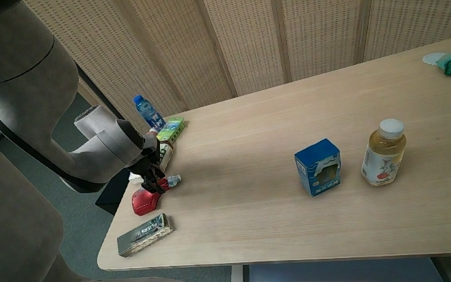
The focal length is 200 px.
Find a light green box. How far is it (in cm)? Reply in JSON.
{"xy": [172, 134], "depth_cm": 89.5}
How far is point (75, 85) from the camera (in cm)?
30.1
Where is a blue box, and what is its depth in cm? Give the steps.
Pixel: (315, 175)
Edges: (300, 177), (340, 157)
Size in the image = √((340 − 300)² + (177 − 157)²) = 45 px
True size ≈ 11.2 cm
Depth = focal length × true size ÷ size in the image = 200 × 11.2 ÷ 45 = 49.8 cm
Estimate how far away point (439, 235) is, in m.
0.406
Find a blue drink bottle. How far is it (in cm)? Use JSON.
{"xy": [148, 114], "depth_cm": 92.3}
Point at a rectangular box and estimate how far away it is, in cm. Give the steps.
Pixel: (130, 243)
Edges: (118, 249), (169, 220)
Size in the image = √((169 − 118)² + (249 − 220)²) = 59 px
True size ≈ 16.7 cm
Depth = focal length × true size ÷ size in the image = 200 × 16.7 ÷ 59 = 56.6 cm
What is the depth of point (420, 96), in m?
0.635
